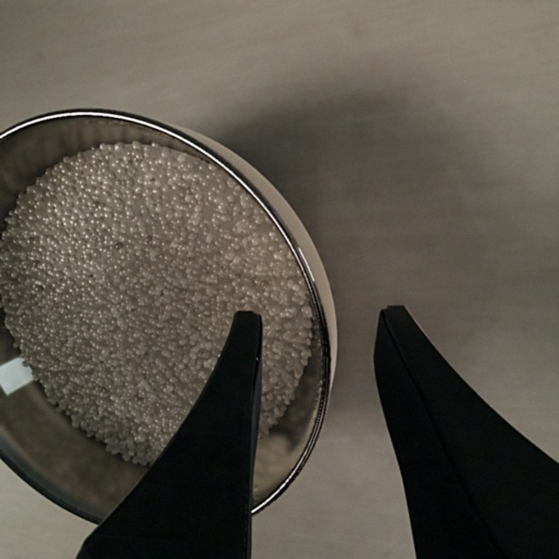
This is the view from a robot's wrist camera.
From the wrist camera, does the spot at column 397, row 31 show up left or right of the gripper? Should be right.
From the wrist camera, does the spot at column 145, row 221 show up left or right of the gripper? Should be left.
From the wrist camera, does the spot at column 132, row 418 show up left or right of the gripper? Should be left.
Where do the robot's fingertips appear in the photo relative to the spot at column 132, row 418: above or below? The robot's fingertips appear above the spot at column 132, row 418 in the photo.
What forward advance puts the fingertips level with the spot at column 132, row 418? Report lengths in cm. That'd be 1.7 cm.
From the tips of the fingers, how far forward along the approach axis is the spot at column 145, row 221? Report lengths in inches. It's 1.8 in.
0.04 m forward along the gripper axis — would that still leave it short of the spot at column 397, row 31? yep
